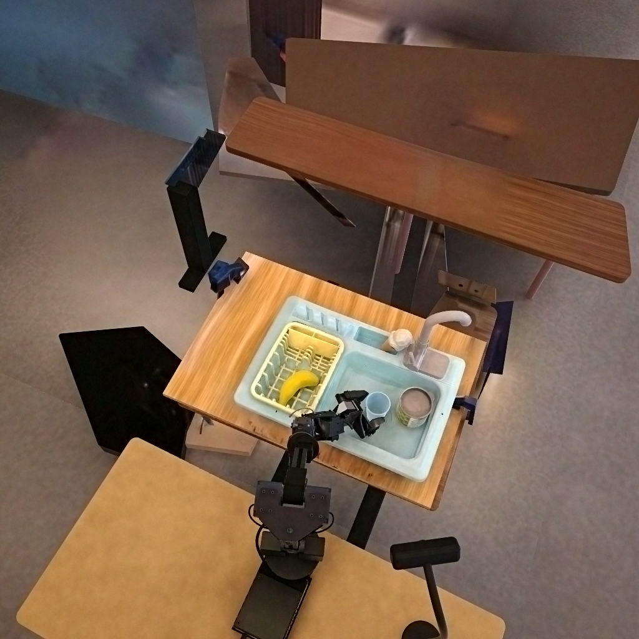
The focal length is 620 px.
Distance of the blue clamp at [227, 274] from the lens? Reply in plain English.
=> Depth: 1.4 m.
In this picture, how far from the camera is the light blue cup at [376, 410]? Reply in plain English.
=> That's 1.3 m.
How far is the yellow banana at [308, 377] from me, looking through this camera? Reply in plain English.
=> Estimated at 1.2 m.
